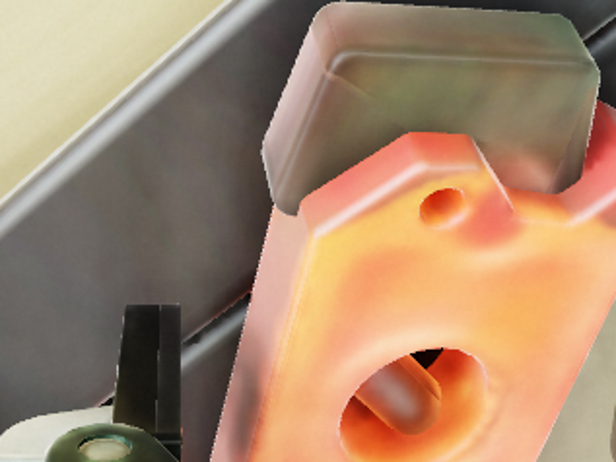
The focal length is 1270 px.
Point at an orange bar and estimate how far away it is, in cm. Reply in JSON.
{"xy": [426, 230], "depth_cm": 14.4}
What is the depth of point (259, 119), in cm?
16.1
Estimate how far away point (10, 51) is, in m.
0.174
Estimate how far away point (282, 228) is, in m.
0.154
